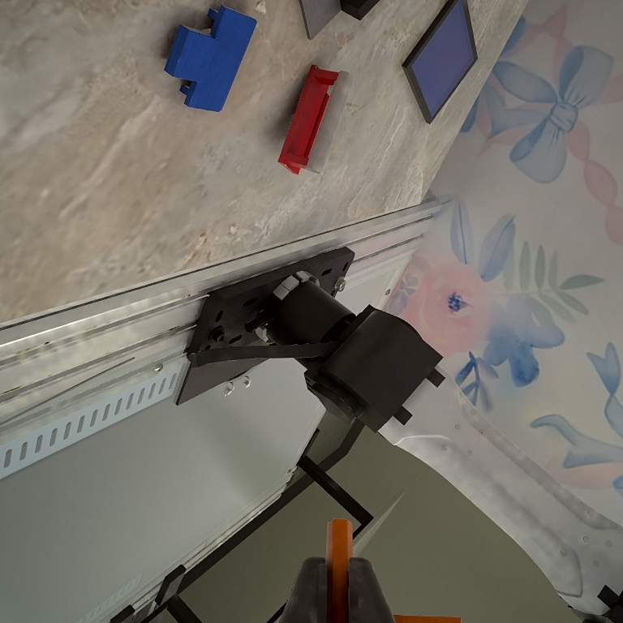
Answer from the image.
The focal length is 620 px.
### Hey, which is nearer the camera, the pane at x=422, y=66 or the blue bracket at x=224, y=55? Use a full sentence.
Between the pane at x=422, y=66 and the blue bracket at x=224, y=55, the lens is nearest to the blue bracket.

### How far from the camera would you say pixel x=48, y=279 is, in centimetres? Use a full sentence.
Relative to the camera, pixel x=48, y=279 sits at a depth of 32.6 cm.

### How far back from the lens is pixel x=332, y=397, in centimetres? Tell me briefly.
In camera coordinates, pixel x=332, y=397 has a depth of 47.0 cm.

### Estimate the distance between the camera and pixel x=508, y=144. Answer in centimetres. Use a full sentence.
In this image, the depth of pixel x=508, y=144 is roughly 70.6 cm.

